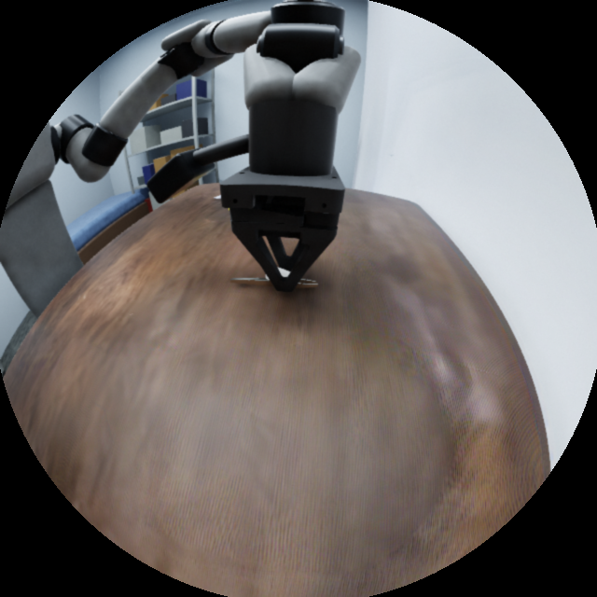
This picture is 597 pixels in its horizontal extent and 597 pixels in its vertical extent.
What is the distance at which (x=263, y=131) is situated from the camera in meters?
0.090

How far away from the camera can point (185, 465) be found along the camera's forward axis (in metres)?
0.082

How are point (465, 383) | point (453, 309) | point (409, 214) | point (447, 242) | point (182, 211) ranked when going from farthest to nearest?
point (409, 214) > point (182, 211) > point (447, 242) > point (453, 309) > point (465, 383)

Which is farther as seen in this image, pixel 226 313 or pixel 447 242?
pixel 447 242

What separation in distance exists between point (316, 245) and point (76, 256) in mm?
500

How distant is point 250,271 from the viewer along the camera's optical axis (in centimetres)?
21.0

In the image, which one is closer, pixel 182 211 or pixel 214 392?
pixel 214 392

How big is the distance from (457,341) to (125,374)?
281 millimetres

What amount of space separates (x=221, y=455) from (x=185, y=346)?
8.5cm

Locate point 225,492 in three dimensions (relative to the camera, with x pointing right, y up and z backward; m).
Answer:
(-0.039, -0.104, -0.075)

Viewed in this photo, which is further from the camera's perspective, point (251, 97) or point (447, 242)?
point (447, 242)

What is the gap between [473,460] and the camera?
78 mm

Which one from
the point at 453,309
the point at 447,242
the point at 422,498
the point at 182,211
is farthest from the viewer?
the point at 182,211

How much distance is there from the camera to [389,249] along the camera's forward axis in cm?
26.0

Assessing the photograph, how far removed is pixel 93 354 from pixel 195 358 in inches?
4.37

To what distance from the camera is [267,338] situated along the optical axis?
0.153 m

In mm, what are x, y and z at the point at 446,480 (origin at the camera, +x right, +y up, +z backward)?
(92, -114, -73)

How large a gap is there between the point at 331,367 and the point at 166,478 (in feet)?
0.432

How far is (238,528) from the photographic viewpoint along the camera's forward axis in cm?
5.9

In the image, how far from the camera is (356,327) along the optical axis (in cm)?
16.3

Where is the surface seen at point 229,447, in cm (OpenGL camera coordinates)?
(-4.0, -8.5, -9.5)

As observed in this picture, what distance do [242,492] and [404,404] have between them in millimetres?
113

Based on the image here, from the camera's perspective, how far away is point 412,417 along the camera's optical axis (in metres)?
0.109
